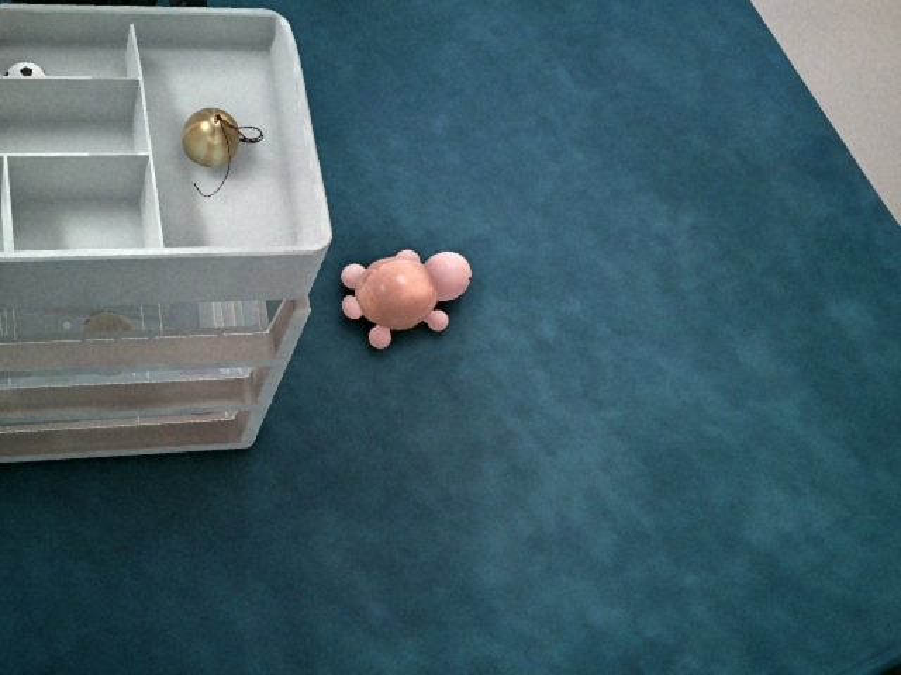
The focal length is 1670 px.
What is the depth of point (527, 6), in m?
1.199
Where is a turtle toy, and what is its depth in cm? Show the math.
Pixel: (385, 303)
Opposite edges: (344, 312), (470, 279)
Size in pixels = √((470 - 344)² + (312 - 279)²) = 130 px
Real size ≈ 8.3 cm
Distance = focal length × real size / size in pixels = 1670 × 8.3 / 130 = 106.6 cm
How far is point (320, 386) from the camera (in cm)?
103.0
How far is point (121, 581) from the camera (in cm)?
94.7
